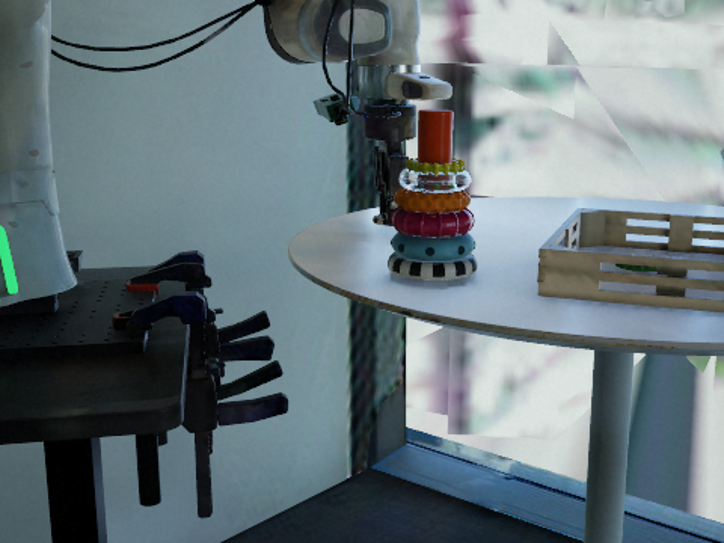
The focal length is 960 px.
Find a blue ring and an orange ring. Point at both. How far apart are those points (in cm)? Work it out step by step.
Blue ring: pixel (453, 248), depth ≈ 108.7 cm
Orange ring: pixel (444, 199), depth ≈ 107.6 cm
Offset across the image ≈ 5.5 cm
Depth offset = 108.7 - 107.6 = 1.1 cm
Straight-line distance = √(offset across the image² + depth offset²) = √(5.5² + 1.1²) = 5.6 cm
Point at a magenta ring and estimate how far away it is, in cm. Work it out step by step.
Pixel: (465, 217)
Opposite edges: (392, 222), (473, 223)
Size in the image = √((473 - 392)² + (223 - 222)²) = 81 px
Physical size ≈ 9.3 cm
Depth = focal length × physical size / size in the image = 960 × 9.3 / 81 = 110.2 cm
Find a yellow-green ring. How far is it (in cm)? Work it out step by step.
Pixel: (438, 168)
Opposite edges: (407, 165), (462, 165)
Size in the image = 462 - 407 = 55 px
Physical size ≈ 6.3 cm
Depth = focal length × physical size / size in the image = 960 × 6.3 / 55 = 110.0 cm
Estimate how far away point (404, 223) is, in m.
1.089
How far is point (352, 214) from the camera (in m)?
1.545
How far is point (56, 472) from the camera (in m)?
1.124
